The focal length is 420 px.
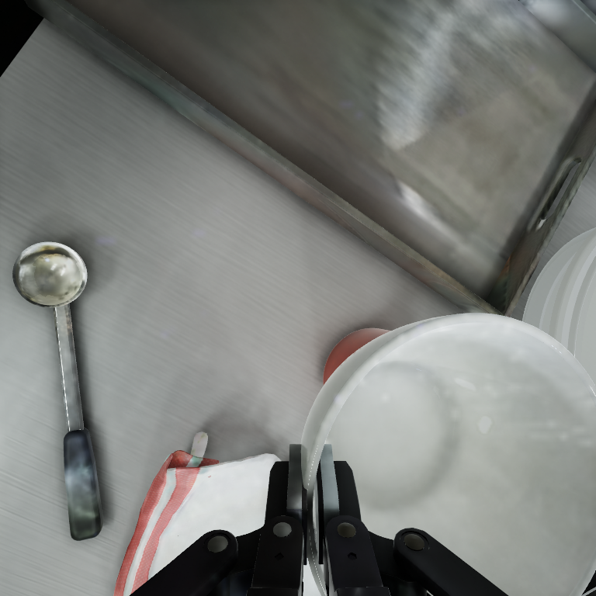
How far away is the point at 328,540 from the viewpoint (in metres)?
0.118

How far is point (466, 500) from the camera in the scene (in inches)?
8.32

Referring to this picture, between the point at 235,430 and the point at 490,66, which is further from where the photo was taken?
the point at 490,66

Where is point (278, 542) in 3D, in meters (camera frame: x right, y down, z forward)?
(-0.005, 0.068, 0.117)

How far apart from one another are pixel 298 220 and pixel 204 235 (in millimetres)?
74

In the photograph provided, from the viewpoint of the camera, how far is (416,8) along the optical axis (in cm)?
34.5

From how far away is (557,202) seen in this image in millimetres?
388

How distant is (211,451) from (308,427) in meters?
0.187

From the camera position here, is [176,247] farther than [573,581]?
Yes

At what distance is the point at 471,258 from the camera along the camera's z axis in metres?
0.361

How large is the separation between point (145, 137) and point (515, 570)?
13.07 inches

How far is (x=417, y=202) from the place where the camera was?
348mm

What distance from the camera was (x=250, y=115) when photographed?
0.315m

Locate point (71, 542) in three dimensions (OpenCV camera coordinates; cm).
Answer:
(-15.9, 17.1, 29.5)

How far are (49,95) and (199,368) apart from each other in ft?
0.707

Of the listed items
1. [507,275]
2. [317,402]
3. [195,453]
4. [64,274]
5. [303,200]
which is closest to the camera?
[317,402]

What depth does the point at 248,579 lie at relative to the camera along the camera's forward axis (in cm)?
11.5
